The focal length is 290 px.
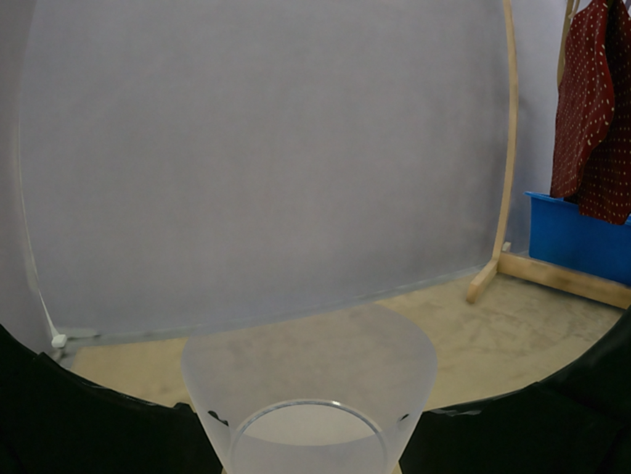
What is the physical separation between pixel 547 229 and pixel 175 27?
2.031ft

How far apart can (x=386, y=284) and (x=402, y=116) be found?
0.722 feet

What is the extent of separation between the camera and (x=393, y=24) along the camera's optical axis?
0.289 meters

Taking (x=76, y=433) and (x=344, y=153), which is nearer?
(x=76, y=433)

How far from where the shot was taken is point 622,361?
0.015 m

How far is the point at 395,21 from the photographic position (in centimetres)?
28.9

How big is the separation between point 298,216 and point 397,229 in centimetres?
13.9

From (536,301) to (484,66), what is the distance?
1.223 feet

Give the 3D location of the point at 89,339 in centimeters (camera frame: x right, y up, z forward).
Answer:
(-23.6, -10.7, 22.9)

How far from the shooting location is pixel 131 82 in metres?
0.201

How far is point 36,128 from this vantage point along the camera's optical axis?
168mm

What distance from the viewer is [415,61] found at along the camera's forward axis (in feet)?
1.036

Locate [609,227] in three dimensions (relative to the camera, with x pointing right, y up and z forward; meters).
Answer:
(0.445, 0.014, 0.285)

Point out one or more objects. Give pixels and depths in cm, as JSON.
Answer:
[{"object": "wooden clothes rack", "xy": [565, 276], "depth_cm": 31.7}, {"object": "translucent round container", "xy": [294, 399], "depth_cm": 10.2}]

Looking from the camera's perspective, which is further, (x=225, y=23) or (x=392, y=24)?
(x=392, y=24)

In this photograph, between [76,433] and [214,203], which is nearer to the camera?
[76,433]

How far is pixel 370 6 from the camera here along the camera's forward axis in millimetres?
271

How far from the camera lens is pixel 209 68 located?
0.228 metres
